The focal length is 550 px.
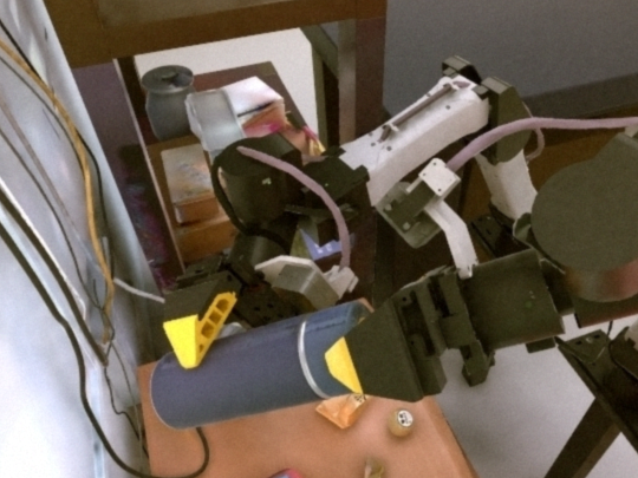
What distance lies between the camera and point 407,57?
1.068 m

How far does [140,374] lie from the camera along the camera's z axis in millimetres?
846

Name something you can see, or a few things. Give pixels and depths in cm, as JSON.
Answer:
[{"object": "dark blue thermos flask", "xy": [225, 371], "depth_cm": 41.7}, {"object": "yellow cable", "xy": [89, 196], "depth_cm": 63.2}]

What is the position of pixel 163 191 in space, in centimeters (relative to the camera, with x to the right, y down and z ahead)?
(-24.4, -7.5, 87.7)

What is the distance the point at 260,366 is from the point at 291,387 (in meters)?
0.028

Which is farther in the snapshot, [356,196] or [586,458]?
[586,458]

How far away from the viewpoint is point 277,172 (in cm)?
49.5

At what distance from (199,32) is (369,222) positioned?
15.14 inches

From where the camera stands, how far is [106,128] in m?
0.594

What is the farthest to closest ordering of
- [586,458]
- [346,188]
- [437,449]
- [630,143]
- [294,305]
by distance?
[586,458] > [437,449] > [346,188] > [294,305] > [630,143]

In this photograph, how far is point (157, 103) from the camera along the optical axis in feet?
3.171

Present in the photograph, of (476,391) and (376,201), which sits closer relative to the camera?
(376,201)

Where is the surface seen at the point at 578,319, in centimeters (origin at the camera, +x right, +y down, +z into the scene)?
(15.3, 4.7, 31.6)

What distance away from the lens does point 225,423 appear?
78.5 centimetres

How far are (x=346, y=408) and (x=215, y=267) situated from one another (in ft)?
1.258

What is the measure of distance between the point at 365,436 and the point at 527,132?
0.461 metres

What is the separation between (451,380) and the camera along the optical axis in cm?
130.1

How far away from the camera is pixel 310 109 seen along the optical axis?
2163 millimetres
